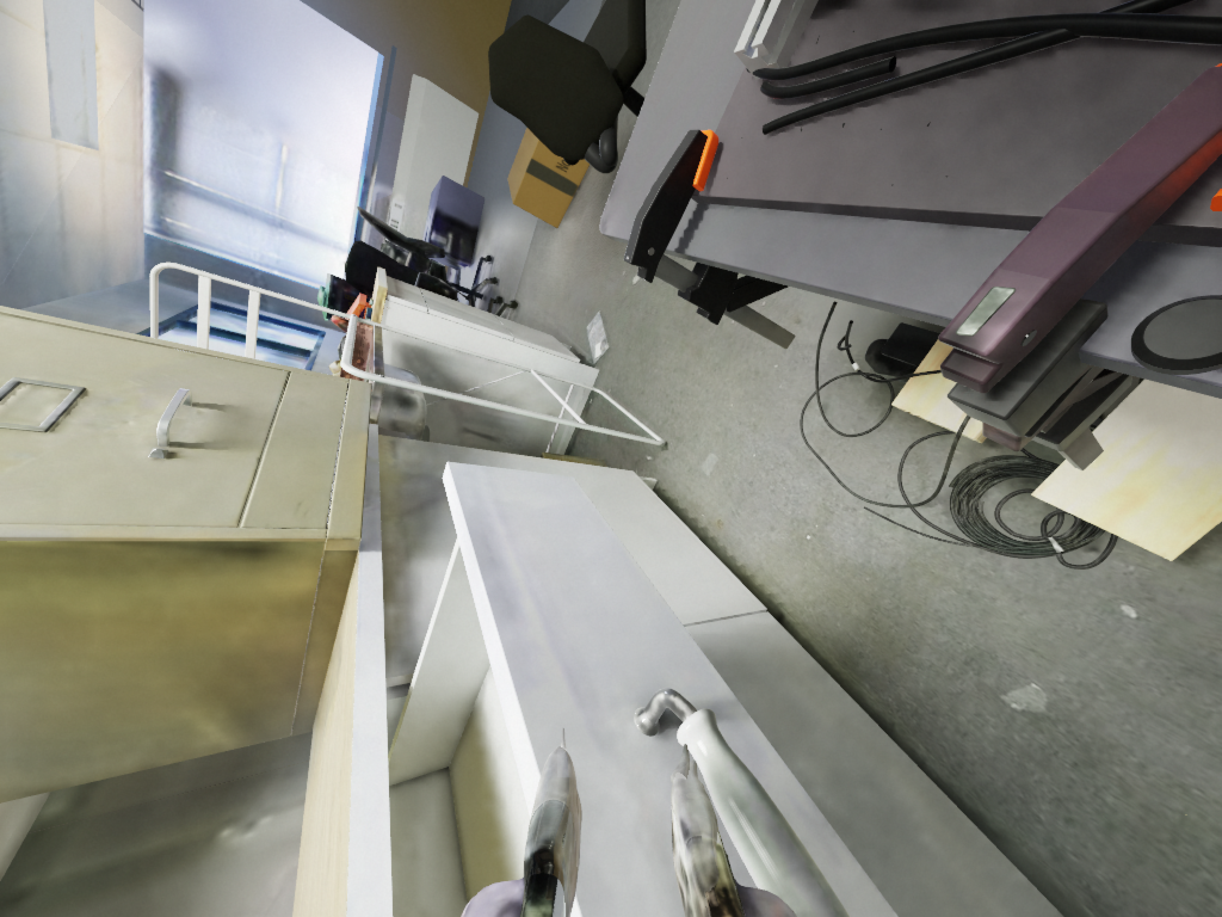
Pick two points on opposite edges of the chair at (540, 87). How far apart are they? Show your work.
Physical size ~ 39.3 cm
Opposite edges: (490, 87), (631, 87)
Size in the image = 631 - 490 = 141 px
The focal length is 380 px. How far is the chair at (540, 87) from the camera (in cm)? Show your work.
Depth = focal length * physical size / size in the image = 380 * 39.3 / 141 = 105.9 cm
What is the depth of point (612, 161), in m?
1.107
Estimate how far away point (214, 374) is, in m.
0.600
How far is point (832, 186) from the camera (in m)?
0.213
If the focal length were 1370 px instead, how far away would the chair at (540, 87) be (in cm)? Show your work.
Depth = focal length * physical size / size in the image = 1370 * 39.3 / 141 = 381.9 cm
